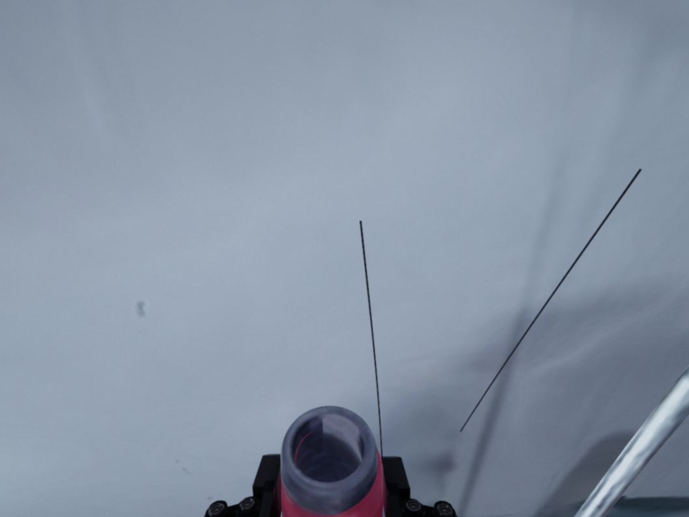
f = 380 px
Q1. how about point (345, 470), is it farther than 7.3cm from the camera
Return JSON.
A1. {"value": true}

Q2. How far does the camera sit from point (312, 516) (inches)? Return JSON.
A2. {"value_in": 4.5}

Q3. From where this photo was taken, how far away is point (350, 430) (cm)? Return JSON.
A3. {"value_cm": 13.3}

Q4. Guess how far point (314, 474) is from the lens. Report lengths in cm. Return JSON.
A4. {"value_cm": 15.4}

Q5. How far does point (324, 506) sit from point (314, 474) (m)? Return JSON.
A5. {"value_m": 0.046}

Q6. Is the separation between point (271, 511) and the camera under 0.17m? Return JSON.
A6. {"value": true}

